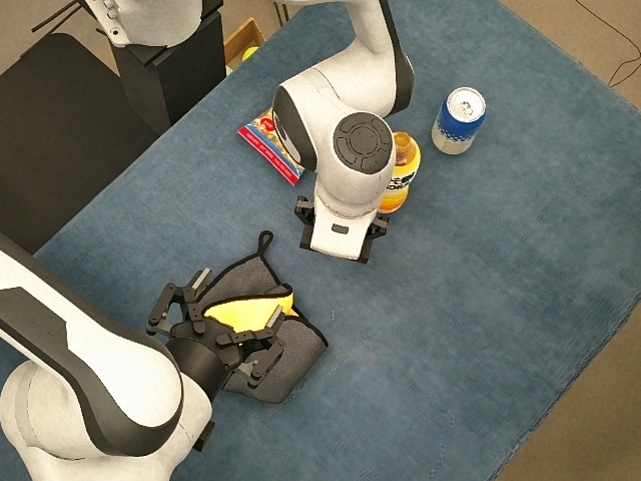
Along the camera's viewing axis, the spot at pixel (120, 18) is 136 cm out.
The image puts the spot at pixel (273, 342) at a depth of 97 cm.
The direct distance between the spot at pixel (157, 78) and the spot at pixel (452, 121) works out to 50 cm.
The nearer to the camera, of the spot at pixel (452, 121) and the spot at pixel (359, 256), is the spot at pixel (359, 256).
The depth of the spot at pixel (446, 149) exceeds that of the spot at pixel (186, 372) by 49 cm.
